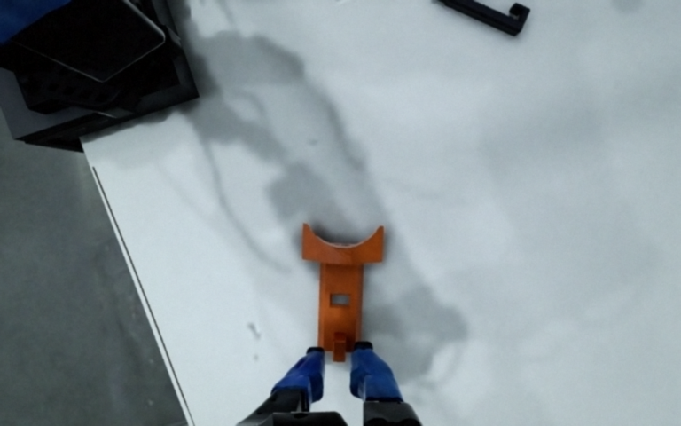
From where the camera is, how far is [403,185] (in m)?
0.201

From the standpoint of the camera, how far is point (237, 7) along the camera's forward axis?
194 millimetres

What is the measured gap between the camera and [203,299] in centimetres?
20.5

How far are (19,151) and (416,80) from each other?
4.155ft

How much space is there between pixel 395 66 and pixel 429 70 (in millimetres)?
22

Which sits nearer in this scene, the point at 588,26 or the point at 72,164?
the point at 588,26

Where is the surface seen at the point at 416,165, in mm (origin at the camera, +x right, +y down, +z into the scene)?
(50, -31, 200)

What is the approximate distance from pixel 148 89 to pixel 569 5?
262mm

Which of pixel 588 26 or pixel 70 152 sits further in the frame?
pixel 70 152

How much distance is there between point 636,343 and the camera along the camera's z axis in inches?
8.16

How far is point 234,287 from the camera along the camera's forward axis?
205 mm

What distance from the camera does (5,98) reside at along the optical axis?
174 mm

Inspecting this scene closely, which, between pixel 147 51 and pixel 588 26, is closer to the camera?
pixel 147 51

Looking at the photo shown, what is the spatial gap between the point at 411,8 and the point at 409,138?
8.1cm

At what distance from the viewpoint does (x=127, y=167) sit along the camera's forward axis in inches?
7.88

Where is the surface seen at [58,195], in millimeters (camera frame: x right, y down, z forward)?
(-866, -53, 940)

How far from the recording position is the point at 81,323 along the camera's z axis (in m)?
0.965

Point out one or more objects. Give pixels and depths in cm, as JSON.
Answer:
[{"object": "orange slotted bar", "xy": [345, 270], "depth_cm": 19.8}, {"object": "black rod", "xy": [509, 24], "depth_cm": 18.7}]
